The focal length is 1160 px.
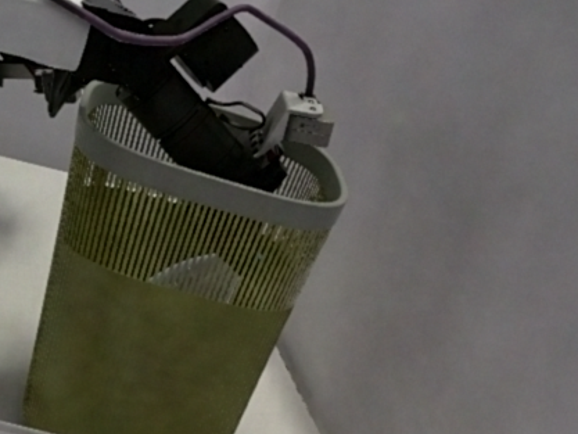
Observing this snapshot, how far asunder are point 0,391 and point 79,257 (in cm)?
21.6

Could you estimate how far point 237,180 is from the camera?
103.4 centimetres

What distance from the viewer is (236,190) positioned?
982mm

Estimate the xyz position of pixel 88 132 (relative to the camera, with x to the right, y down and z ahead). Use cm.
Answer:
(-16.8, -7.0, 99.2)

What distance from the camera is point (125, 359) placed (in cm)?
104.4

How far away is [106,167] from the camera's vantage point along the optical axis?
3.220 feet

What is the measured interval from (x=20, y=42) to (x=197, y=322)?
28.2 centimetres

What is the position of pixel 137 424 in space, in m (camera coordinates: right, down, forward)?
(-0.140, 0.192, 1.071)

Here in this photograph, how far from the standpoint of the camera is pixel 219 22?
40.05 inches

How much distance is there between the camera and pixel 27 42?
3.040 feet

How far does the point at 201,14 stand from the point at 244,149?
0.125 meters

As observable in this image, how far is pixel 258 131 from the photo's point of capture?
42.25 inches

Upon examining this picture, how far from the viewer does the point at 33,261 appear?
4.813 feet
